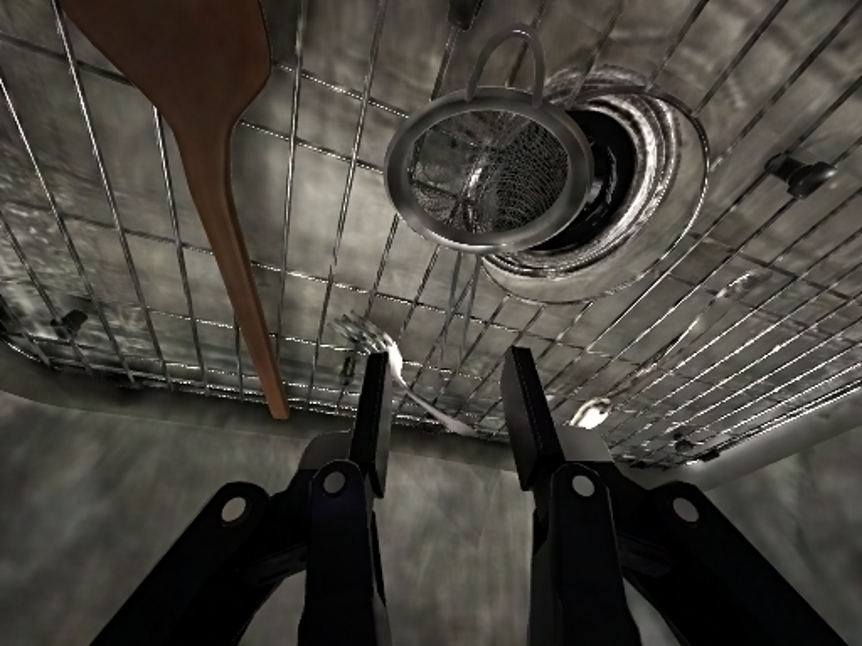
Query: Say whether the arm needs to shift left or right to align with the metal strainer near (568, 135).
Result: I'm going with right.
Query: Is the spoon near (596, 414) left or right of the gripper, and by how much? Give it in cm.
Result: 14.5 centimeters to the right, approximately.
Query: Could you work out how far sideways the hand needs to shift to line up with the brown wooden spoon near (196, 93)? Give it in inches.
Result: Roughly 3.8 inches to the left.
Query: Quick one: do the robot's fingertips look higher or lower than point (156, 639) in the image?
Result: In the image, the robot's fingertips appear higher than point (156, 639).
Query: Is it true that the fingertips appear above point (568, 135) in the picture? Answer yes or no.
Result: No.
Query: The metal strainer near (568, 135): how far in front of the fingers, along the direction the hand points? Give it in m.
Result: 0.041 meters from the fingertips.
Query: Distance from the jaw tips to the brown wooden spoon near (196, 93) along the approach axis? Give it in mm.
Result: The brown wooden spoon near (196, 93): 79 millimeters.
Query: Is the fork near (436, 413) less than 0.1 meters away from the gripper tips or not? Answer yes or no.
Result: no
